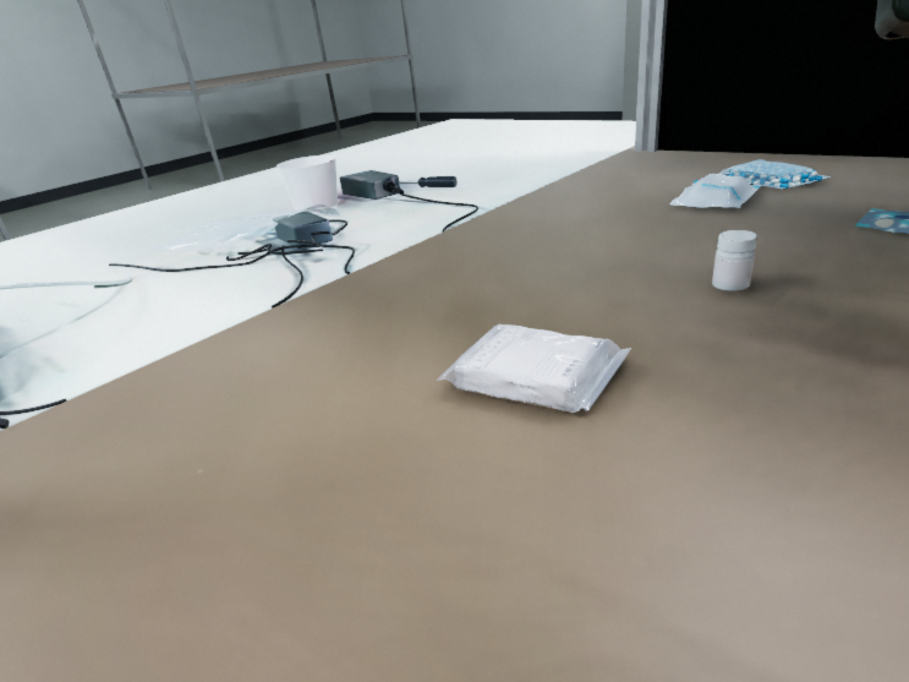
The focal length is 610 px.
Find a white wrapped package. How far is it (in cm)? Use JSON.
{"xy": [547, 359], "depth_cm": 44.2}
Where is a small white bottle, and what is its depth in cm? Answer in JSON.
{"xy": [726, 263], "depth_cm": 56.2}
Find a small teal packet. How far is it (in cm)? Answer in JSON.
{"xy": [892, 219], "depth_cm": 67.3}
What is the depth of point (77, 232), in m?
1.043
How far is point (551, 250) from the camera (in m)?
0.721
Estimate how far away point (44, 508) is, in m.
0.397
